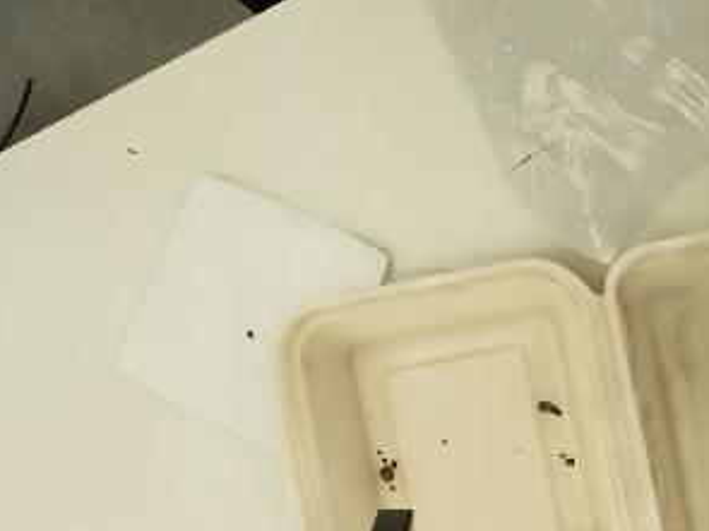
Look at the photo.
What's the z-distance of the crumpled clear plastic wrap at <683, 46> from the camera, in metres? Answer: Estimated at 0.364 metres.
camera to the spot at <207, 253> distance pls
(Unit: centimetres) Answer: Roughly 46.9 centimetres.
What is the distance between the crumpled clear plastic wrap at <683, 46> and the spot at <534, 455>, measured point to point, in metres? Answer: approx 0.207 metres
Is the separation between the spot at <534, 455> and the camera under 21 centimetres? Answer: No
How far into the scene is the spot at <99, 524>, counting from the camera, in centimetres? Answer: Maybe 48.0 centimetres.
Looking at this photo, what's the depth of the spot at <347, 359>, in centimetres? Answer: Somewhere near 42.8 centimetres.
